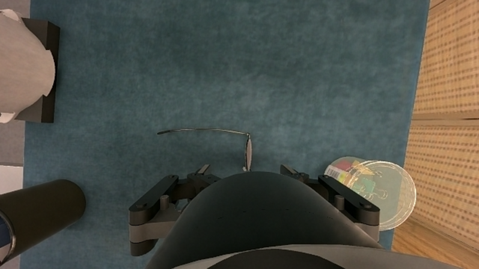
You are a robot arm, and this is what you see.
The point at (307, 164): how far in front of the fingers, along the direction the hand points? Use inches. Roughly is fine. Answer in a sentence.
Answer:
The fingertips would draw even with the point at (307, 164) after a forward move of 3 in.
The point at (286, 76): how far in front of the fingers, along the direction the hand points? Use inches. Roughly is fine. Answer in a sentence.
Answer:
The fingertips would draw even with the point at (286, 76) after a forward move of 3 in.
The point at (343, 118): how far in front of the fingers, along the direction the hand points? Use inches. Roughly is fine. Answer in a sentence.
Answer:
The fingertips would draw even with the point at (343, 118) after a forward move of 3 in.
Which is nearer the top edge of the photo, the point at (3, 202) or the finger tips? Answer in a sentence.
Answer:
The finger tips are closer to the top edge than the point at (3, 202).
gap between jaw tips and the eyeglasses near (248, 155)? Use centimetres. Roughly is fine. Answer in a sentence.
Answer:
The separation between the fingertips and the eyeglasses near (248, 155) measures 4 cm.
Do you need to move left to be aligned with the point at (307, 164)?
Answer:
No
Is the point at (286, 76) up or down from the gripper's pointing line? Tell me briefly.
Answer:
It's up.
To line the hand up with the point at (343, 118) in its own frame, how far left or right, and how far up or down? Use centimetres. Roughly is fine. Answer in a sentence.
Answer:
Move the gripper 18 cm to the right and 7 cm up.
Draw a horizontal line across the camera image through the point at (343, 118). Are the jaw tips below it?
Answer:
Yes.
